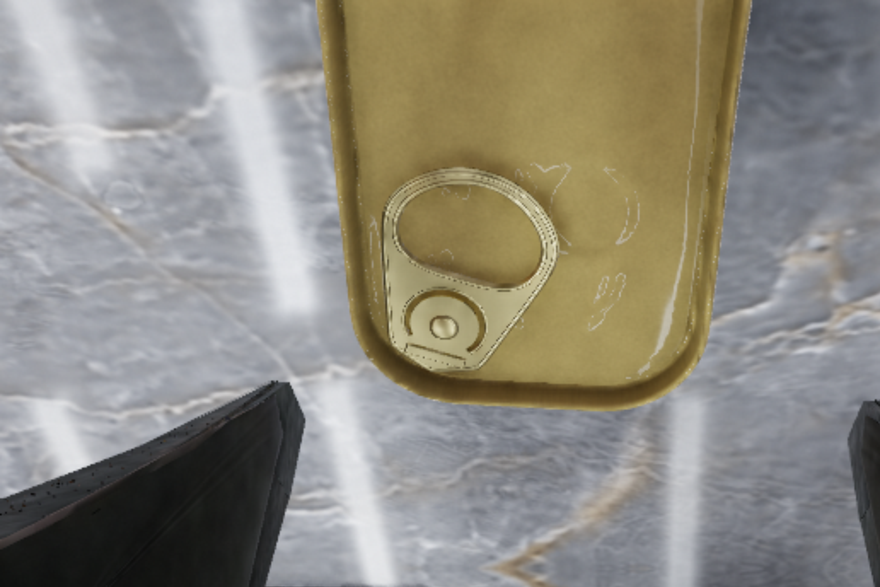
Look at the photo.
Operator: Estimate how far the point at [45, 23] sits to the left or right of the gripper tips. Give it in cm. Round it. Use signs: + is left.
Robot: 10
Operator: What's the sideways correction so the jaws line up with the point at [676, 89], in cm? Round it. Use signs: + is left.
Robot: -1
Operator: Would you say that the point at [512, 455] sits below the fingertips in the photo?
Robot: yes
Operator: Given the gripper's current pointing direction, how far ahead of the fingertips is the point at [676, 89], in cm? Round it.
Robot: 2
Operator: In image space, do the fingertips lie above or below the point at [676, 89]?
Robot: below
